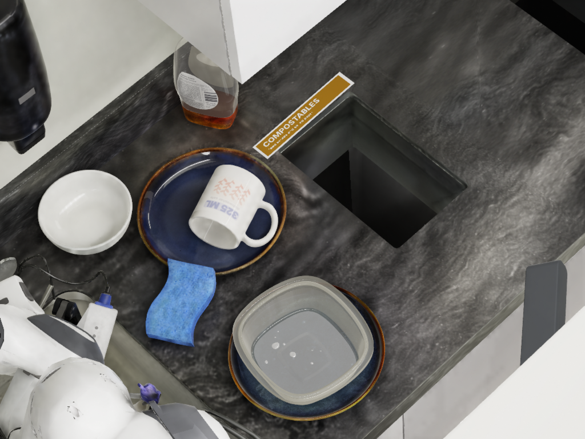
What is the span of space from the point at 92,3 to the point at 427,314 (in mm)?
641

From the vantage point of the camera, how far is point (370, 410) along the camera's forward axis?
8.319 feet

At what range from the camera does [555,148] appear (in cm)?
274.6

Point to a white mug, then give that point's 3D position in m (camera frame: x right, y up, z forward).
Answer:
[235, 190], at (-0.082, 0.042, 2.640)

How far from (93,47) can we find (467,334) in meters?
0.665

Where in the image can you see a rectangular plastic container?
(311,292)

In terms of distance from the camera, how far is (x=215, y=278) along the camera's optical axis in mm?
2620

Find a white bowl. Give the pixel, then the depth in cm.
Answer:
(77, 219), 272.4 cm

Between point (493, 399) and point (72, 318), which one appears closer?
point (493, 399)

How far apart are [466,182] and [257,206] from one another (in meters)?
0.316

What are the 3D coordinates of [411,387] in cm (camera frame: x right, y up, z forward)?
(16.5, -23.2, 255.1)

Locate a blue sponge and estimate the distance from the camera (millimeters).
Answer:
[181, 308], 2599 millimeters

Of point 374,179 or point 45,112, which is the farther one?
point 374,179

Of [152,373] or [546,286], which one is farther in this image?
[152,373]

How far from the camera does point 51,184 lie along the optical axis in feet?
8.876

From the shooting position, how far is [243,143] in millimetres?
2788

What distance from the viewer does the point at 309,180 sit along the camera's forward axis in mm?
2744

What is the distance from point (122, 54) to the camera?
266.7 cm

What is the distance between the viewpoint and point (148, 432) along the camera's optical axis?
1910mm

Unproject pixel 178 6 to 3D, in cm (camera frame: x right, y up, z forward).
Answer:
(-14.1, 26.3, 227.2)

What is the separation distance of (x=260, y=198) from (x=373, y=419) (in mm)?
372
